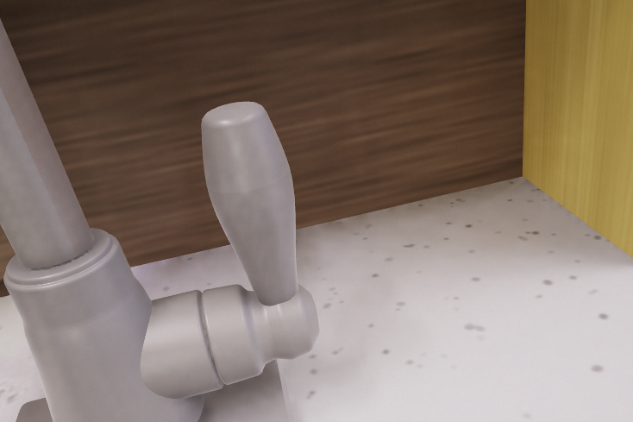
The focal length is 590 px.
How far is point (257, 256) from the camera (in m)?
0.155
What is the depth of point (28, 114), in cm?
13.0
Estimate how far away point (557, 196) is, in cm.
29.0
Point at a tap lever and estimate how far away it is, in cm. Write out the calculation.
Position in the image: (262, 218)
Endpoints: (229, 103), (279, 303)
Span in pixels = √((279 − 229)² + (303 − 103)²) = 206 px
Physical span ≈ 5.5 cm
Depth = focal length × physical span / span in pixels = 590 × 5.5 / 206 = 15.8 cm
